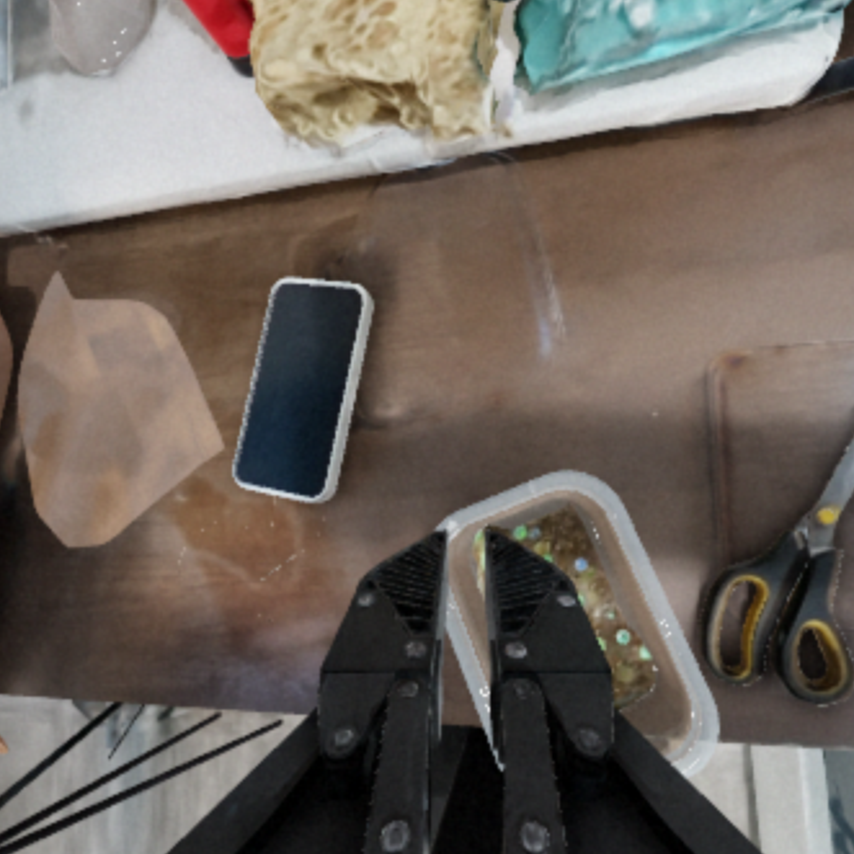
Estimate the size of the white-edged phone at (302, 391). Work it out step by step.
Real span: about 15.8 cm
Endpoints: (280, 495), (327, 281)
Span in the image = sqrt((327 - 280)^2 + (495 - 281)^2) = 219 px
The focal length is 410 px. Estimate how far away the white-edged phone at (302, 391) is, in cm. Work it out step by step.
Distance from the camera = focal length * real span / span in the image = 410 * 15.8 / 219 = 29.6 cm
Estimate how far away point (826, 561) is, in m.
0.223
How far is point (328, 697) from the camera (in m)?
0.080
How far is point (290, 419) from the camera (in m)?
0.293
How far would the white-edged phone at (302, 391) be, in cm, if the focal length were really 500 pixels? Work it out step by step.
Distance from the camera = focal length * real span / span in the image = 500 * 15.8 / 219 = 36.1 cm
